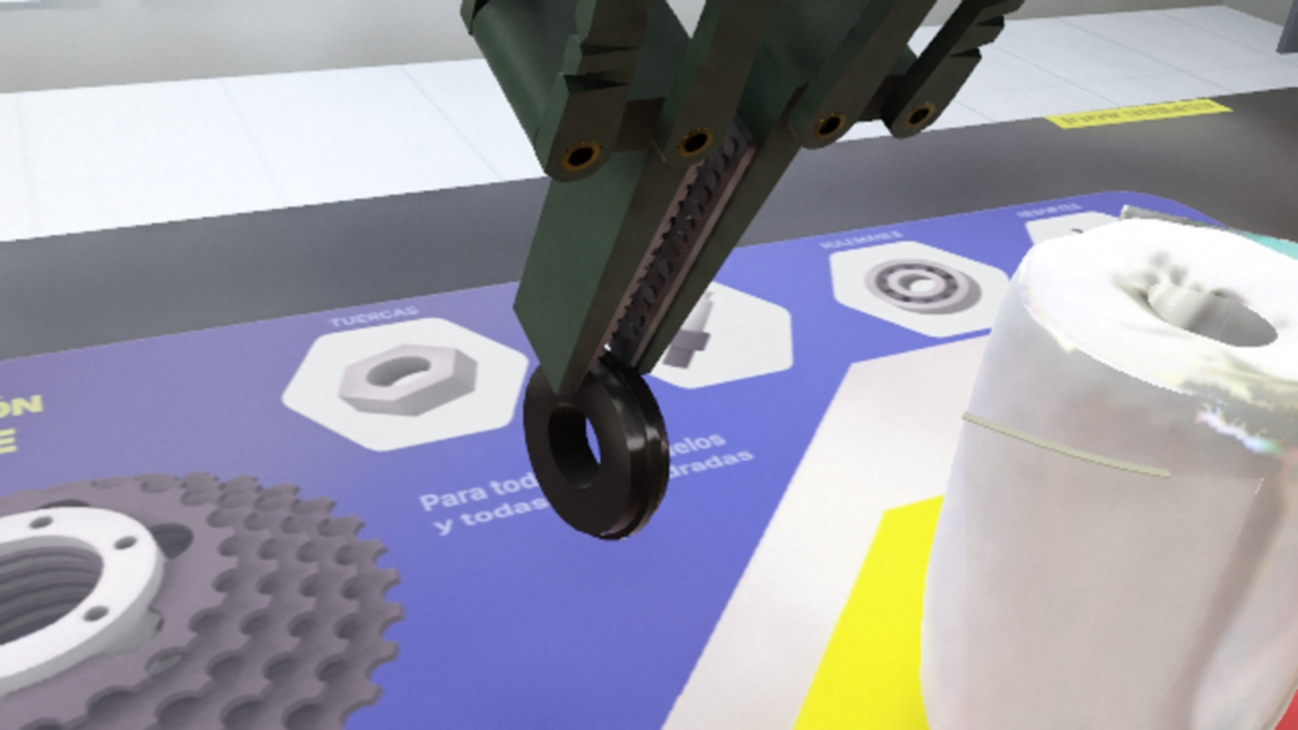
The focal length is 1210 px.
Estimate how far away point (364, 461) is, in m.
0.353
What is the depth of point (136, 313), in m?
0.418
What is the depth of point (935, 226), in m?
0.525
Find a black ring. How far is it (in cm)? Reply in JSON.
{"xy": [619, 420], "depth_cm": 23.8}
